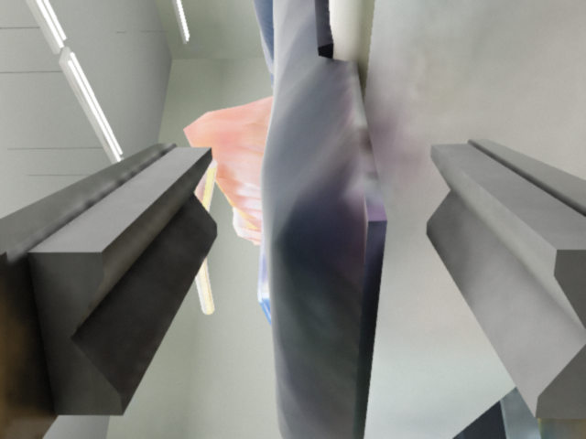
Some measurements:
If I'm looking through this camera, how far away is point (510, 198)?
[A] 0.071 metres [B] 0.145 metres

A

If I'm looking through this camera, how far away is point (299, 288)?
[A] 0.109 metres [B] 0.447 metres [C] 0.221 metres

A

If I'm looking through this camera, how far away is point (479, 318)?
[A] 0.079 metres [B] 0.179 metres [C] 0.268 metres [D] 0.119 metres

A

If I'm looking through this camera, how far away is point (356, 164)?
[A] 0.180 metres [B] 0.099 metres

B

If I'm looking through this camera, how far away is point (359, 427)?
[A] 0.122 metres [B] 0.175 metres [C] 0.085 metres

A

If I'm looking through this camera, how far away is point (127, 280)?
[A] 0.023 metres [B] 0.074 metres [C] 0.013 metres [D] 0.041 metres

B

